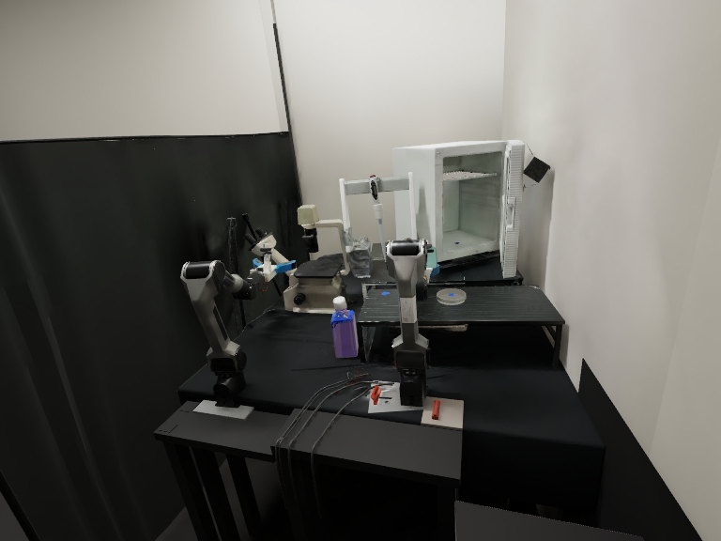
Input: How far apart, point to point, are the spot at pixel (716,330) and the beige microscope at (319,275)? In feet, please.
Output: 3.9
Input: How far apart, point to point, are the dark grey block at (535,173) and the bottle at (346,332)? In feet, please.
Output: 2.5
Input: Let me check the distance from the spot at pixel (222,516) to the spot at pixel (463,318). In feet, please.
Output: 3.4
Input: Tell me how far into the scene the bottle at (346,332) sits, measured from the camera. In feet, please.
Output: 3.9
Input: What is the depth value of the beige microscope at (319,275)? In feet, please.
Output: 4.8
